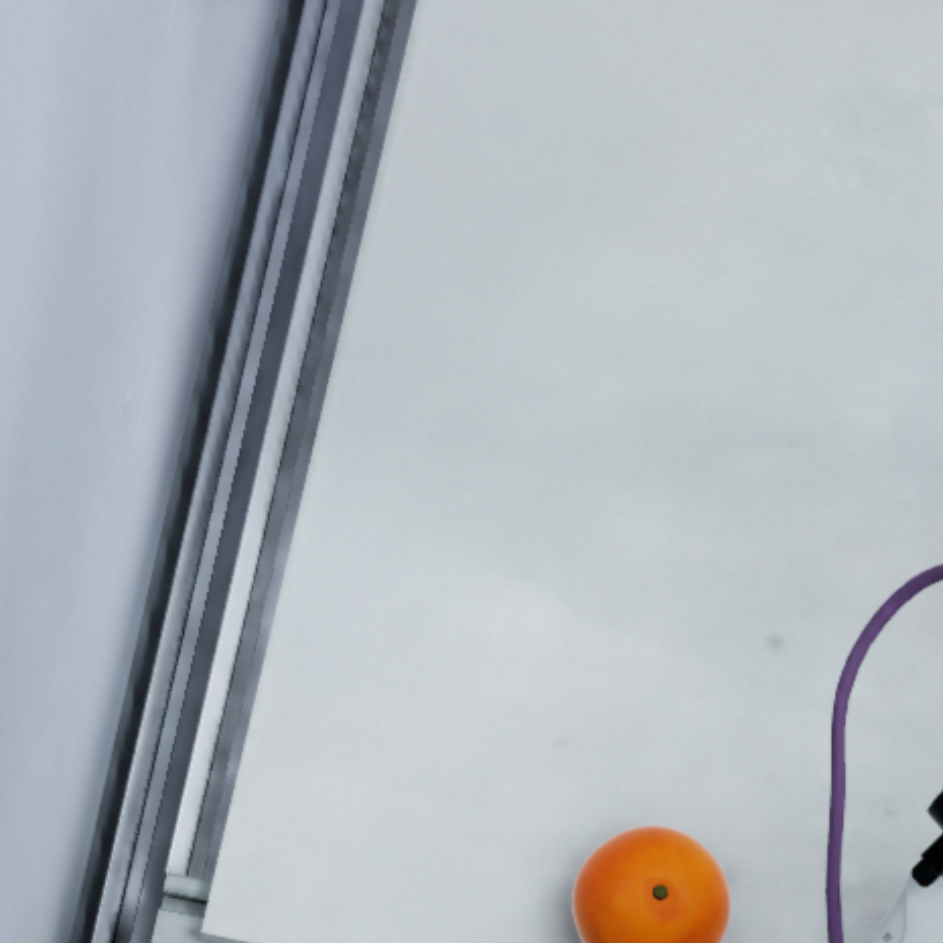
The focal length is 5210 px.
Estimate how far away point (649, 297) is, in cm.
271.4
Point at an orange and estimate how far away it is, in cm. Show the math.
Location: (660, 907)
Edges: (582, 939), (721, 869)
Size in the image = sqrt((721 - 582)^2 + (939 - 869)^2) = 156 px
True size ≈ 7.7 cm
Depth = focal length * true size / size in the image = 5210 * 7.7 / 156 = 257.2 cm
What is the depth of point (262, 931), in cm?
260.5
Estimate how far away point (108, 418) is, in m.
2.46
